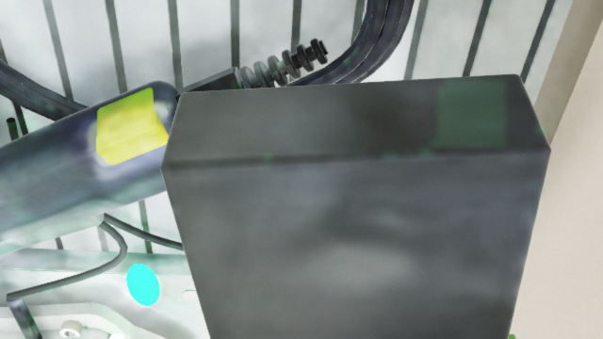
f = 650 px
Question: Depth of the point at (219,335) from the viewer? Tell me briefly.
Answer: Estimated at 0.123 metres.

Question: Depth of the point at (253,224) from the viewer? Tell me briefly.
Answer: Estimated at 0.103 metres.

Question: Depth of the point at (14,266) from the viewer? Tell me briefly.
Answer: Estimated at 0.425 metres.

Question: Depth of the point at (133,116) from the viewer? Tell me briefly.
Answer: Estimated at 0.298 metres.

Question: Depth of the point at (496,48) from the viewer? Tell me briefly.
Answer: Estimated at 0.324 metres.

